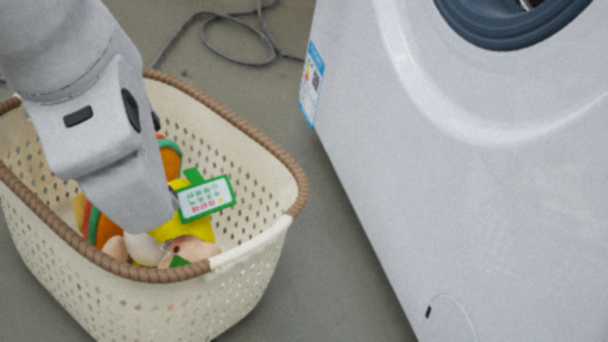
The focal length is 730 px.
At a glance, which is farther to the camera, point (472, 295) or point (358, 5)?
point (358, 5)

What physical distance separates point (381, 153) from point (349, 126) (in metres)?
0.092

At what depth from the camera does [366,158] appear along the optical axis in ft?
2.656

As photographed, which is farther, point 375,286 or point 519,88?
point 375,286

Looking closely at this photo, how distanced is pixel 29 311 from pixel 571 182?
19.93 inches

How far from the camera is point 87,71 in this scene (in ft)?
1.630

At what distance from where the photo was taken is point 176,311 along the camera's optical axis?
2.008 feet

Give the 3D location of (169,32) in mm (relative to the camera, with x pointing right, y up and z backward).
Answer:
(-218, 224, -1183)

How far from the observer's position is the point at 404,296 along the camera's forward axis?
736 mm

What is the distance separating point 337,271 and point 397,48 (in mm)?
258

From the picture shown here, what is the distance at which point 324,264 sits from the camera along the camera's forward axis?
829 millimetres

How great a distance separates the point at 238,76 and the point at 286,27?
0.671 feet

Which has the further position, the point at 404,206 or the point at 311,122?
the point at 311,122

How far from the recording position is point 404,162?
0.721 meters

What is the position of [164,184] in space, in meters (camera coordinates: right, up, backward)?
(-0.108, -0.011, -0.567)

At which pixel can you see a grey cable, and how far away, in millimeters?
[206,11], 1241 millimeters

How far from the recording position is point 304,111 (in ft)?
3.296

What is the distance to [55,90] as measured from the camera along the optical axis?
497 millimetres
